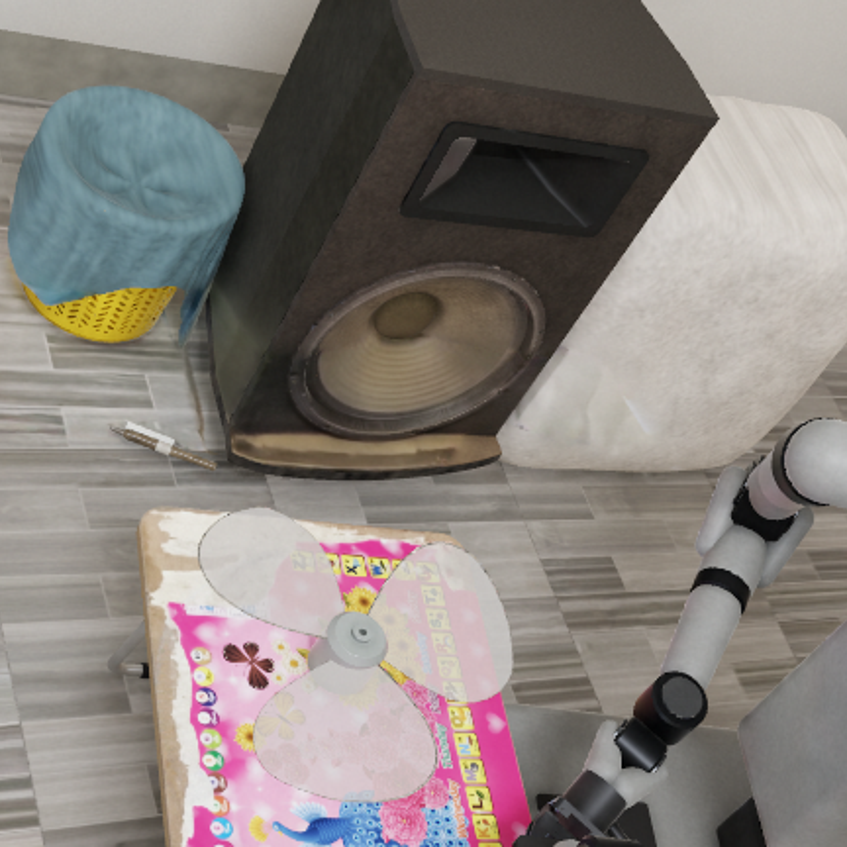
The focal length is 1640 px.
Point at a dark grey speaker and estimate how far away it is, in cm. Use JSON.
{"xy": [353, 222], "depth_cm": 193.0}
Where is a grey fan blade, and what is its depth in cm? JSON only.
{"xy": [444, 606], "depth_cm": 180.2}
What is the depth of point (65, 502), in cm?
209.2
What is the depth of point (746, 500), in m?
1.83
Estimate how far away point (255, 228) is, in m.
2.17
